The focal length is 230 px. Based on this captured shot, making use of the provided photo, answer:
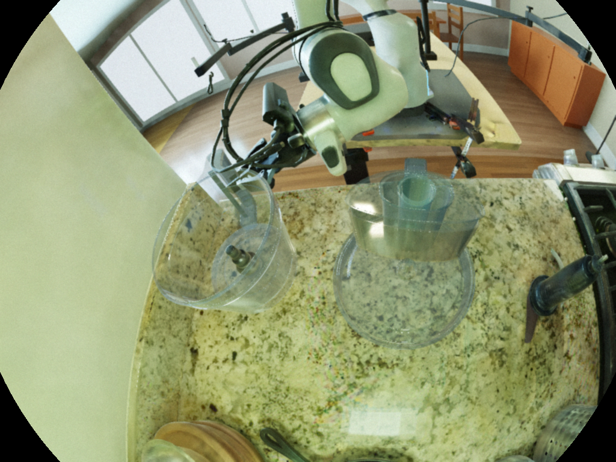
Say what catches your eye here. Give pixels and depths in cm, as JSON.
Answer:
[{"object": "black food processor blade", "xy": [553, 288], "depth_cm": 17.7}, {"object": "clear food processor bowl", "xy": [240, 256], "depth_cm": 35.0}, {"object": "clear food processor lid", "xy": [385, 306], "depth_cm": 26.6}, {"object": "food pusher", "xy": [456, 206], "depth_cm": 19.6}, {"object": "black small skillet", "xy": [290, 450], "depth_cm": 20.5}]

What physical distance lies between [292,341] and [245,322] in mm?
88

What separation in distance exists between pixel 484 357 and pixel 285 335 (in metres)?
0.291

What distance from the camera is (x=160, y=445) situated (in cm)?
16.0

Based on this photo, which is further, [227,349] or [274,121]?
[227,349]

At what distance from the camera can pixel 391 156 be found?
162.0 cm

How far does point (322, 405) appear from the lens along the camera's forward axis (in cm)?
25.5

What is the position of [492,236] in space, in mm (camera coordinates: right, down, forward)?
(296, 9, 292)

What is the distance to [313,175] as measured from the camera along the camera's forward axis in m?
1.746

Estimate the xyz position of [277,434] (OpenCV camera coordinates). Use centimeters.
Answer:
(-4.0, 26.6, 22.1)

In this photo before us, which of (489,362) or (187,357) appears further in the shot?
(187,357)

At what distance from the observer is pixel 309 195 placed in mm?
443

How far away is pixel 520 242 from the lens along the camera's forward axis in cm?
26.9

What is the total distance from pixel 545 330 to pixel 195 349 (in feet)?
1.890

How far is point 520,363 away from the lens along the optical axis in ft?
0.619

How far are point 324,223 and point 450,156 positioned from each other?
1.582 m

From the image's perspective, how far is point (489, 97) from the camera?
52.4 centimetres

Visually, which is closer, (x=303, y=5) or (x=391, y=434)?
(x=391, y=434)
